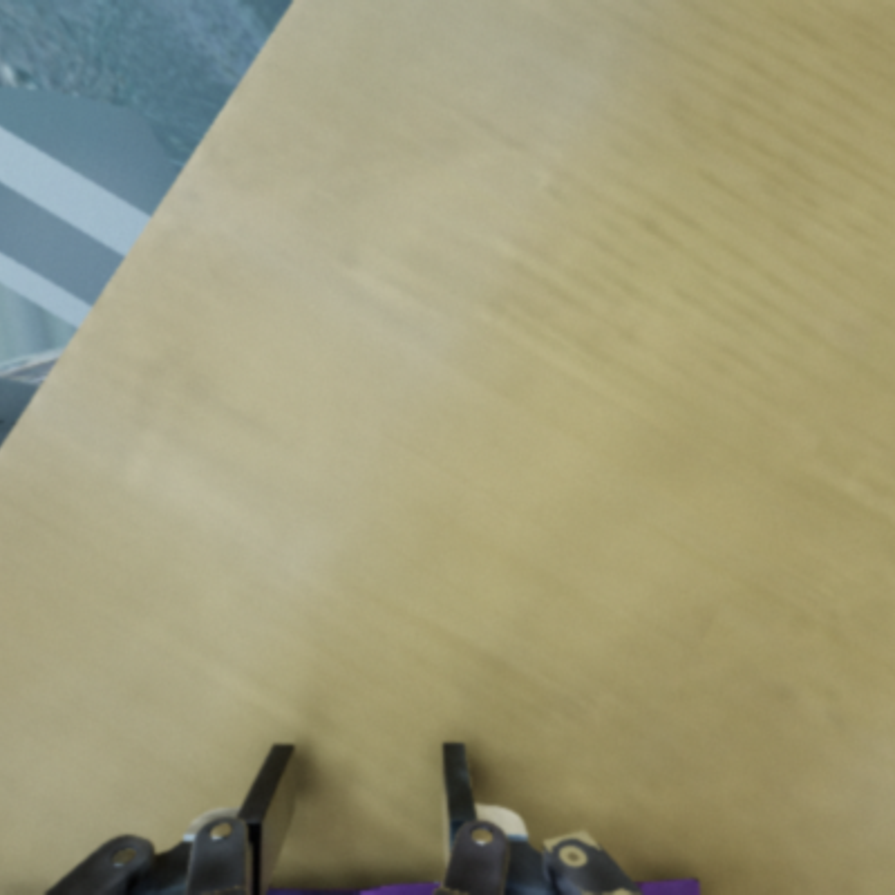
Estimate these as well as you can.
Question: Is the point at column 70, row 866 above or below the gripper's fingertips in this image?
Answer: In the image, the point at column 70, row 866 is below the gripper's fingertips.

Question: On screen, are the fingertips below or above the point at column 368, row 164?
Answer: In the photo, the fingertips are below the point at column 368, row 164.

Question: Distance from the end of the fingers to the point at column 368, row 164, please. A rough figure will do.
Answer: The distance from the fingertips to the point at column 368, row 164 is 0.20 metres.

